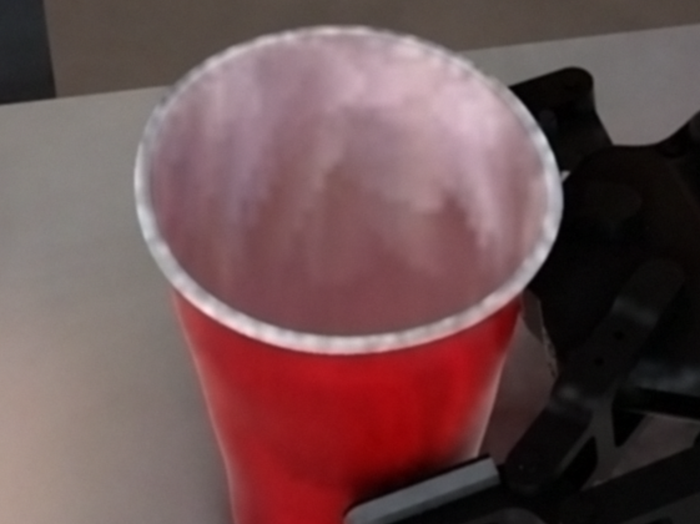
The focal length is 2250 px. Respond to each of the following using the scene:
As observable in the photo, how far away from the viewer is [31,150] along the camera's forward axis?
674mm

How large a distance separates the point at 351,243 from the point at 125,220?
106 millimetres

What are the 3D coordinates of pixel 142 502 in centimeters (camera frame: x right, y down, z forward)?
(-5.4, 6.3, 58.9)

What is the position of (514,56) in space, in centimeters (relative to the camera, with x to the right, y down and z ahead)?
(5.1, -6.4, 70.2)

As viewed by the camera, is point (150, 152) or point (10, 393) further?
point (10, 393)

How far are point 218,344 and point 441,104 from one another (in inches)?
3.40

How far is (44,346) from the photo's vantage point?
0.624 m

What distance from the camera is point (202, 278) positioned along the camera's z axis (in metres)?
0.541

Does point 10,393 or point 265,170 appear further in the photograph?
point 10,393

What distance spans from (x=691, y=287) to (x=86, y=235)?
0.190 m

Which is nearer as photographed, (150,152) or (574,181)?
(150,152)

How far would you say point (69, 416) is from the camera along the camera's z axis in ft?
1.994

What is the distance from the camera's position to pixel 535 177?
517 mm

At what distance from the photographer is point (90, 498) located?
59.0 cm

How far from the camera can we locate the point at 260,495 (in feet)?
1.807

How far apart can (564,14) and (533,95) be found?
123.0cm

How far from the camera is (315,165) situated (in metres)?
0.553

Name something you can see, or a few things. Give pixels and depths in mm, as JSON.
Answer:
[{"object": "red cup", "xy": [320, 154], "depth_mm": 550}]
